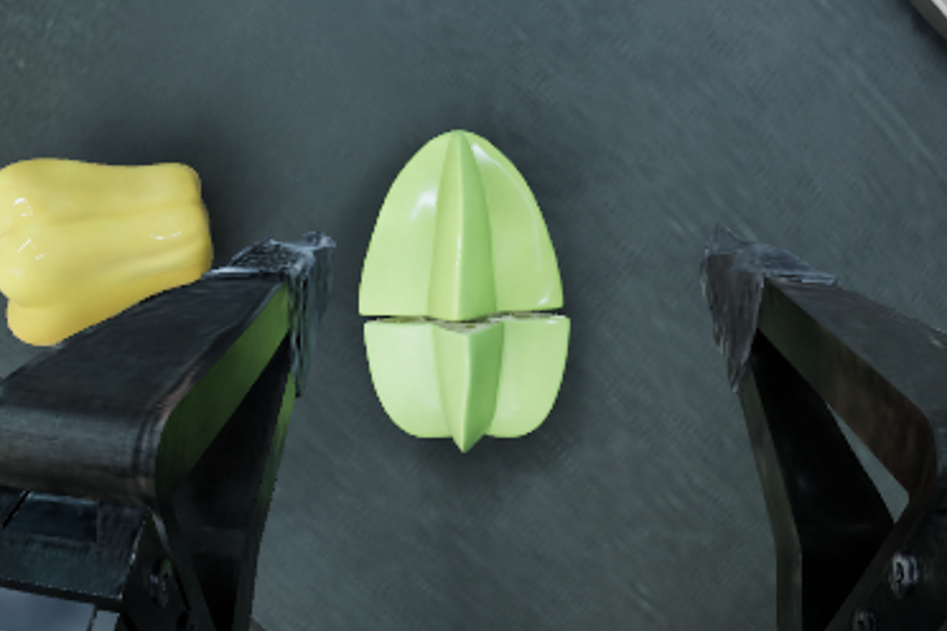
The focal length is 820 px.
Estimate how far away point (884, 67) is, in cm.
22.0
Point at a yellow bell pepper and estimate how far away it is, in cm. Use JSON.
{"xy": [64, 260], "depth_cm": 17.9}
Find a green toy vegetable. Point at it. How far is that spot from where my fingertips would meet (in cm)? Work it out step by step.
Where the fingertips would meet: at (519, 240), depth ≈ 14.9 cm
Green toy vegetable: at (482, 222), depth ≈ 19.3 cm
Forward = object depth − fingertip depth = 19.3 − 14.9 = 4.4 cm
Right of the fingertips ≈ -0.6 cm
Down from the fingertips ≈ -0.6 cm
Distance = √(forward² + right² + down²) = √(4.4² + (-0.6)² + (-0.6)²) = 4.5 cm
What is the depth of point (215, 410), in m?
0.089
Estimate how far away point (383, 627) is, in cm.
23.9
